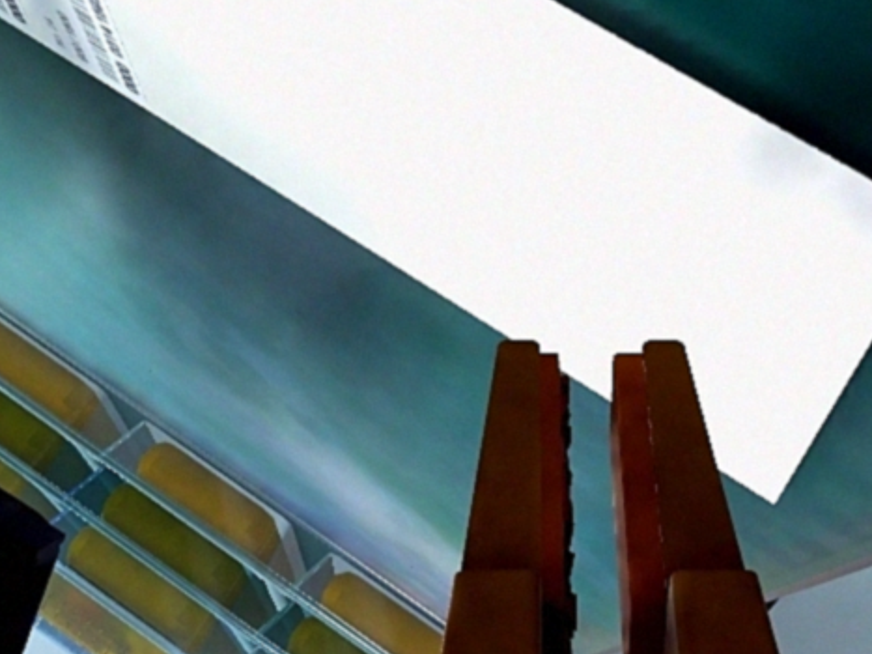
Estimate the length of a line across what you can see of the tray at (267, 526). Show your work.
Real size ≈ 2.2 cm
Edge pixels: (169, 496), (203, 450)
Apparent size = √((203 − 169)² + (496 − 450)²) = 57 px
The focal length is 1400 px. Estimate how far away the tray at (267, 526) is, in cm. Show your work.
Depth = focal length × real size / apparent size = 1400 × 2.2 / 57 = 54.0 cm
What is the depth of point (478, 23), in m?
0.164
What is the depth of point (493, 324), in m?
0.239
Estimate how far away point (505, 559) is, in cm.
12.0
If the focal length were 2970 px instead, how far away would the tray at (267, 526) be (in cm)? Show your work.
Depth = focal length × real size / apparent size = 2970 × 2.2 / 57 = 114.6 cm
